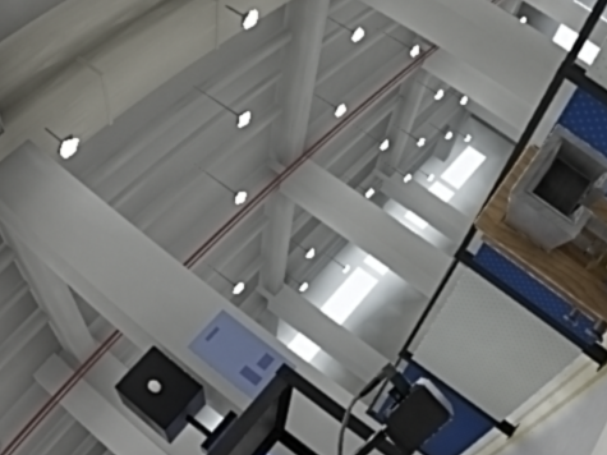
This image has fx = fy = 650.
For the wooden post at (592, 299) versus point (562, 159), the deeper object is the wooden post at (592, 299).
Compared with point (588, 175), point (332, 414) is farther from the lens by 120.5 centimeters.
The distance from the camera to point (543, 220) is 17.4 centimeters.
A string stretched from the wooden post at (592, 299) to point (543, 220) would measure 9.1 centimeters.
